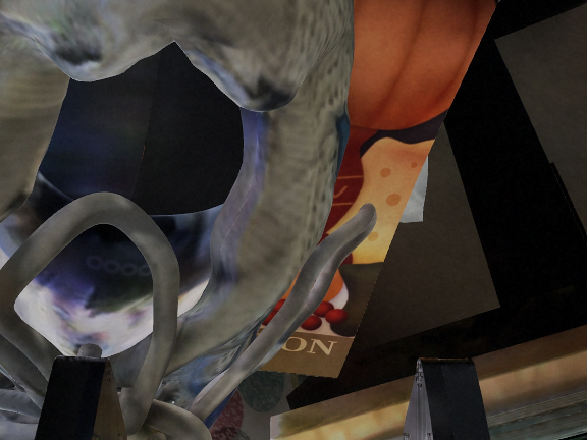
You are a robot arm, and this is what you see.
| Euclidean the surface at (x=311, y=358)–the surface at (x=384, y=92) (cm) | 13 |
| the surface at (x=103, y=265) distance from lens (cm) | 19 |
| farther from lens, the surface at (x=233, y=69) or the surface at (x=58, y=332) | surface at (x=58, y=332) |
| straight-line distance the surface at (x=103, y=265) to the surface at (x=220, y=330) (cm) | 4 |
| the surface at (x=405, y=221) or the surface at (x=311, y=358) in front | surface at (x=311, y=358) |
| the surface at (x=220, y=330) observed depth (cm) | 17 |
